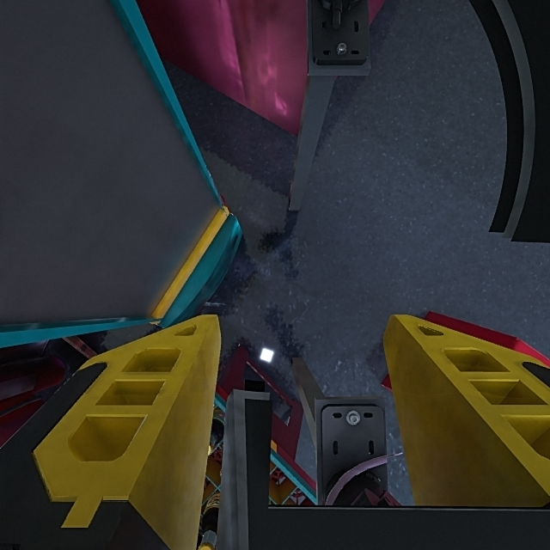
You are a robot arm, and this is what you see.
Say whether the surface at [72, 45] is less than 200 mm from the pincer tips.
no
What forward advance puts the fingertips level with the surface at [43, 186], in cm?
29.2 cm
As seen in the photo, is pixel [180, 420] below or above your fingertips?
below
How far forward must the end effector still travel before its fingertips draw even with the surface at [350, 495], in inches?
1.6 in
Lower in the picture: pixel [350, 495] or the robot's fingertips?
pixel [350, 495]
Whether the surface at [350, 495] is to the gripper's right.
yes
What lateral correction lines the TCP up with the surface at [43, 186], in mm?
277 mm to the left
